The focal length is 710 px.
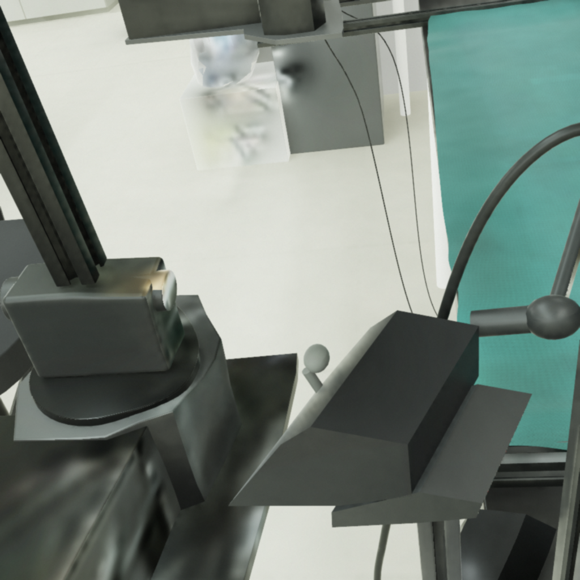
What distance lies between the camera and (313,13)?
3.367 feet

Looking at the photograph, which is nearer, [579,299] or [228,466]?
[228,466]

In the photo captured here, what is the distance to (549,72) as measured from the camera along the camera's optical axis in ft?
2.753

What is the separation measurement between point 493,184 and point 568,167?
0.072 metres

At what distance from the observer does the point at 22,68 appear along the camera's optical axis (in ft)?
0.909

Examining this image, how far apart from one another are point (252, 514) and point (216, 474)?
33 millimetres

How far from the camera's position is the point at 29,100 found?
28.2cm

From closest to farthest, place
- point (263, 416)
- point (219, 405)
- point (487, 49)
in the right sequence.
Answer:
1. point (219, 405)
2. point (263, 416)
3. point (487, 49)

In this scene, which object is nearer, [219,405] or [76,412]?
[76,412]

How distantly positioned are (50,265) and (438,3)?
1.013m

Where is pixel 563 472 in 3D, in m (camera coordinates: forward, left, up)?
(0.375, -0.145, -0.097)

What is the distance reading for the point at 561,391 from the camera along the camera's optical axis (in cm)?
41.6

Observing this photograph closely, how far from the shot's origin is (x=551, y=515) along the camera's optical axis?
363 mm

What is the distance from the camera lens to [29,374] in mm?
374

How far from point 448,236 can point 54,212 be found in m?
0.367

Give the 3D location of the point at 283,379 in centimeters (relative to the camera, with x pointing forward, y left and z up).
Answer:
(43.5, 0.4, -5.5)

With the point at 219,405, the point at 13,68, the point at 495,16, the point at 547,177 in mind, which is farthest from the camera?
the point at 495,16

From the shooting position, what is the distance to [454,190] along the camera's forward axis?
646mm

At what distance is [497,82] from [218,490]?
647mm

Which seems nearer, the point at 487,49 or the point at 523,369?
the point at 523,369

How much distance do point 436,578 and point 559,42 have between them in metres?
0.807

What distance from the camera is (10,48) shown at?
269 mm

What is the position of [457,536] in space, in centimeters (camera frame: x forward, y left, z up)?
(27.9, -6.6, -9.7)
